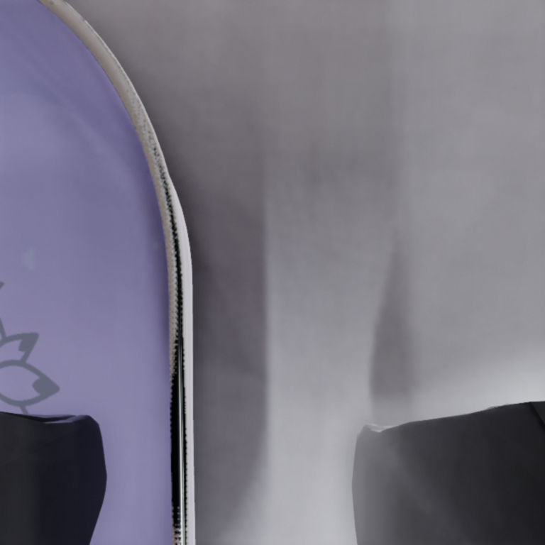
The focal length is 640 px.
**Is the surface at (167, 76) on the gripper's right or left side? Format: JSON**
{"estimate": "left"}

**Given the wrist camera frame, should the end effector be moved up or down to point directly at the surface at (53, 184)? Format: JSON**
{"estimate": "up"}

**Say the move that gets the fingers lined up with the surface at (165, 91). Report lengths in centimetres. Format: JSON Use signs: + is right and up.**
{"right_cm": -1.4, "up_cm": 3.4}

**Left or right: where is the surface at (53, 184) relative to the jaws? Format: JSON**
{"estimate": "left"}

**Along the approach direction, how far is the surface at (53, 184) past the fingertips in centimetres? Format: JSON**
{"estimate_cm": 5.1}

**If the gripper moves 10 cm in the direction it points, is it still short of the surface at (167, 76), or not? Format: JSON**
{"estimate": false}

